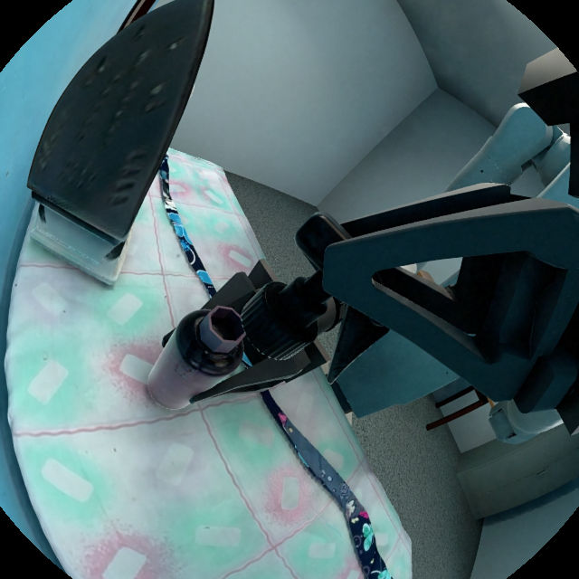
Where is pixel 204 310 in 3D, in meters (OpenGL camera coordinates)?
(-0.051, -0.013, -0.143)

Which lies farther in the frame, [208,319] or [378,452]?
[378,452]

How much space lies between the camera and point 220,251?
0.35 metres

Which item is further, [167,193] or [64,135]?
[167,193]

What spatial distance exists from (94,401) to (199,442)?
9.5 centimetres

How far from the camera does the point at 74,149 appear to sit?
0.12m

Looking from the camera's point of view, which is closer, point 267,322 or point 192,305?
point 267,322

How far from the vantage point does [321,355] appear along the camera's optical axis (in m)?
0.19

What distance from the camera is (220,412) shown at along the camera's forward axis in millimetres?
210

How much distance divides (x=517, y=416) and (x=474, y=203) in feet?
1.17

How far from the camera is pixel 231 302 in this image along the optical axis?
0.580ft

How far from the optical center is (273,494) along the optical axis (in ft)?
0.60

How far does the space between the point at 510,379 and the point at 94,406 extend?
9.64 inches

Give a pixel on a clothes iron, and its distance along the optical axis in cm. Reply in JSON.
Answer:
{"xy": [141, 116], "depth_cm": 12.5}

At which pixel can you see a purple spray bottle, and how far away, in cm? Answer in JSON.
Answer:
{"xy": [220, 346], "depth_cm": 12.2}

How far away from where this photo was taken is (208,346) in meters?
0.12

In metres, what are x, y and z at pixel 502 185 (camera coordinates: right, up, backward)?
(0.082, 0.040, -0.065)

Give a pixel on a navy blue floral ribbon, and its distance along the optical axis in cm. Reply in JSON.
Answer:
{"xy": [365, 530], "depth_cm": 19.3}

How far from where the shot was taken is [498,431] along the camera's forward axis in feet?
1.00

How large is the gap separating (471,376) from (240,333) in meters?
0.11
